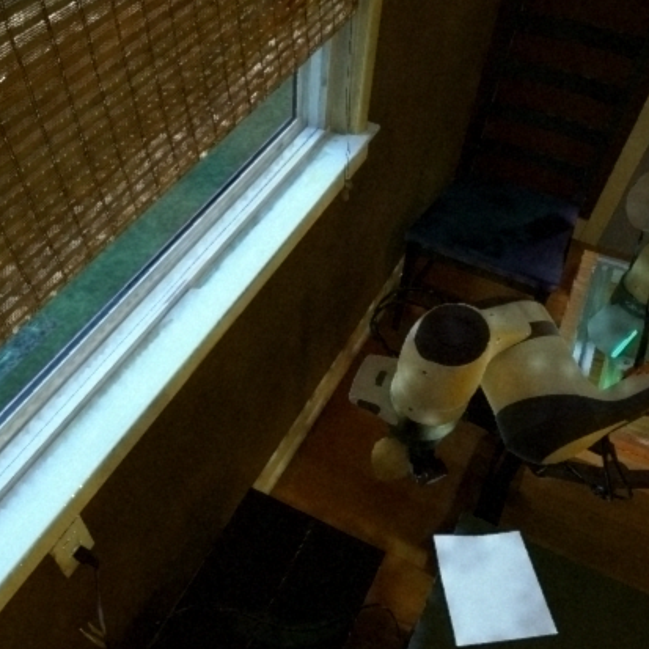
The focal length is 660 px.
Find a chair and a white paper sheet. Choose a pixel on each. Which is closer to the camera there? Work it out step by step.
Chair: pixel (469, 234), depth ≈ 209.9 cm
White paper sheet: pixel (502, 594), depth ≈ 112.9 cm
Compare the depths: 112.9 < 209.9
Answer: white paper sheet
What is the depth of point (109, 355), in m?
1.114
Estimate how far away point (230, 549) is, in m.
1.489
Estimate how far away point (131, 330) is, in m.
1.147
